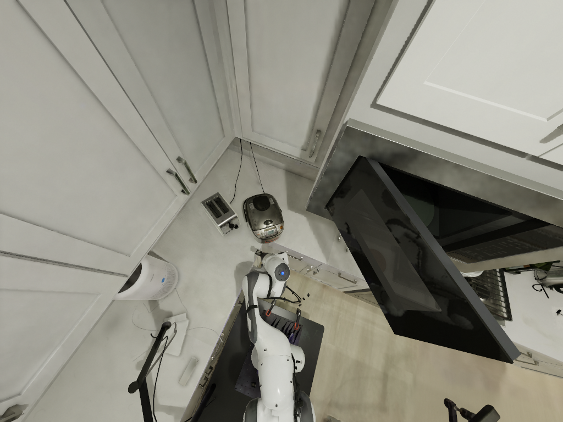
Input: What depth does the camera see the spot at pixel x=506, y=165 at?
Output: 41.8 centimeters.
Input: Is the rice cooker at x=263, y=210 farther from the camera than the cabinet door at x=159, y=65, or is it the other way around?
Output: The rice cooker.
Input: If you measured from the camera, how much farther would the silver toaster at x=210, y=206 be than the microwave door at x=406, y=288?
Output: 76.0 centimeters.
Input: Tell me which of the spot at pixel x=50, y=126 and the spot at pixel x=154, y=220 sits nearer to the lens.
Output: The spot at pixel x=50, y=126.
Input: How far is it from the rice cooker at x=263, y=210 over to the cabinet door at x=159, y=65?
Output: 82.1 centimeters.
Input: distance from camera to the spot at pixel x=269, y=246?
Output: 153.7 centimeters.
